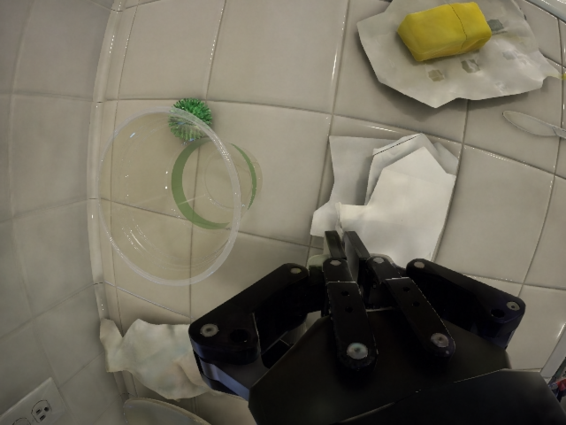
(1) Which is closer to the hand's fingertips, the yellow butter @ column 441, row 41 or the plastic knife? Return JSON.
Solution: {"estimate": "yellow butter"}
